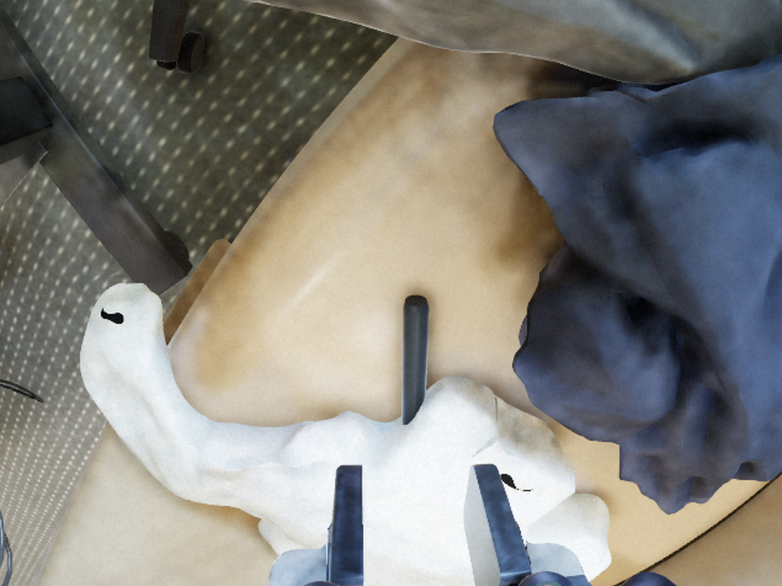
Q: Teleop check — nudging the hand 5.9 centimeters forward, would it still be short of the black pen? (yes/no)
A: Yes
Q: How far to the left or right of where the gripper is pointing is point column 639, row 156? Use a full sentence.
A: Centering the tool tip on point column 639, row 156 calls for a sideways translation of 6.1 centimeters to the right.
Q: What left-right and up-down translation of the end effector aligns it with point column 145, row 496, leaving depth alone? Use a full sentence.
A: To center point column 145, row 496 on the tool axis, the gripper moves 14.7 centimeters to the left and 11.0 centimeters down.
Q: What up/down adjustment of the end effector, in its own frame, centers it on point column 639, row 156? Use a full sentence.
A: Aligning the fingers with point column 639, row 156, as seen in the wrist camera, takes a vertical move of 8.4 centimeters up.
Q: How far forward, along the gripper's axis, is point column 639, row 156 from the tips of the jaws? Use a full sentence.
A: Measured along the approach axis, the fingertips are short of point column 639, row 156 by 2.6 centimeters.
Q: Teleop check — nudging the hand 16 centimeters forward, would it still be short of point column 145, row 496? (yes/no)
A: No
